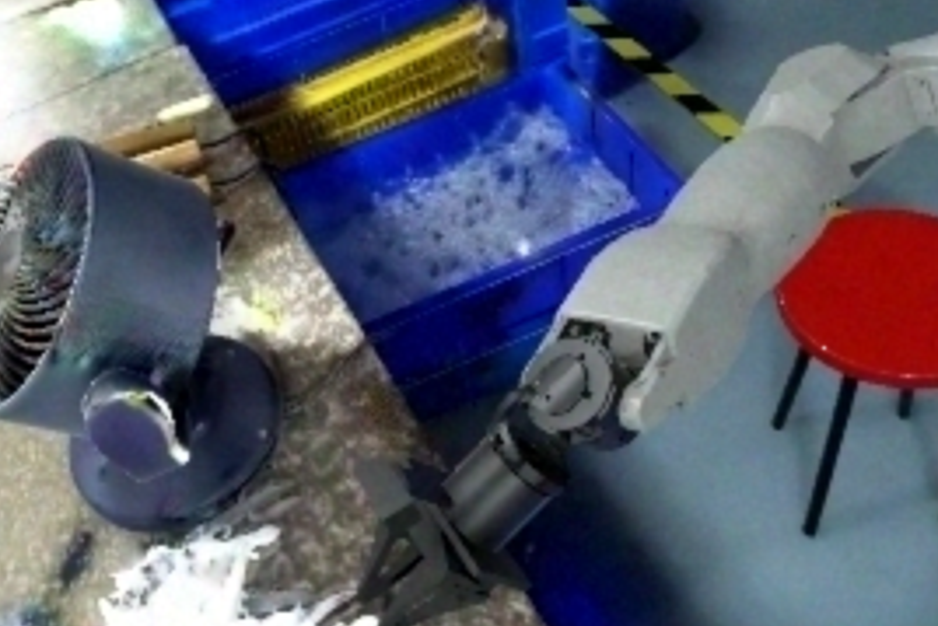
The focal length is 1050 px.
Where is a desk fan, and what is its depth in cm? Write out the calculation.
Pixel: (78, 313)
Edges: (47, 430), (216, 227)
Size in pixels = √((216 − 47)² + (430 − 227)²) = 264 px
Real size ≈ 18.2 cm
Distance from the camera = focal length × real size / size in pixels = 1050 × 18.2 / 264 = 72.4 cm
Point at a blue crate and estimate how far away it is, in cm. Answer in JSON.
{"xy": [428, 326], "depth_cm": 159.9}
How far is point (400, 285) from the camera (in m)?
1.711
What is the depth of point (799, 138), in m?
0.839
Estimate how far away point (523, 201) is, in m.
1.774
